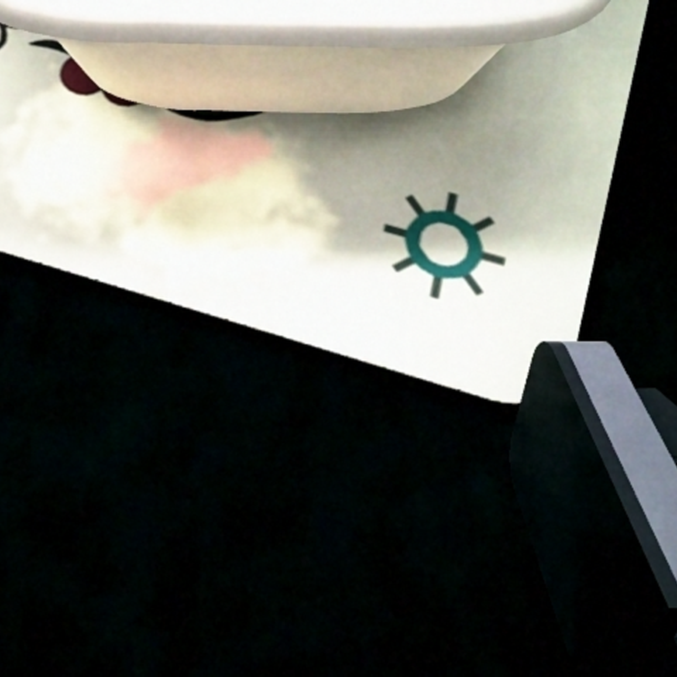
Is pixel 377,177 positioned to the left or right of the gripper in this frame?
right
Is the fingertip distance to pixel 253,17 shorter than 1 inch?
no
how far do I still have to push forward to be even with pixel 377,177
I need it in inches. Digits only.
3.7
